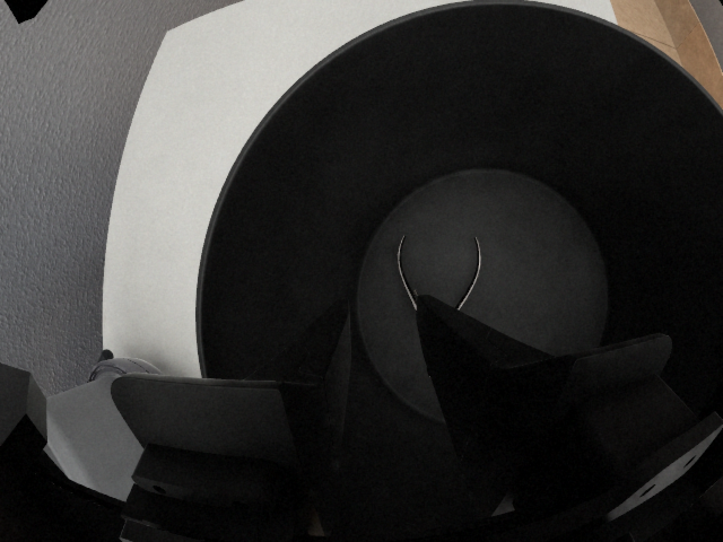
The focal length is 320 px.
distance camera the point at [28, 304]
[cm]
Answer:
27 centimetres
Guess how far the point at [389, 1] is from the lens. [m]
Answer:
0.23 metres
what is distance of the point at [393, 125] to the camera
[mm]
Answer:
133 millimetres
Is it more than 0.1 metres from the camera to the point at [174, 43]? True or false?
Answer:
true
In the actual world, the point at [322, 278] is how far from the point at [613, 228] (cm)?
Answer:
19 centimetres
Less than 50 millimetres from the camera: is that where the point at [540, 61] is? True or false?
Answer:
false
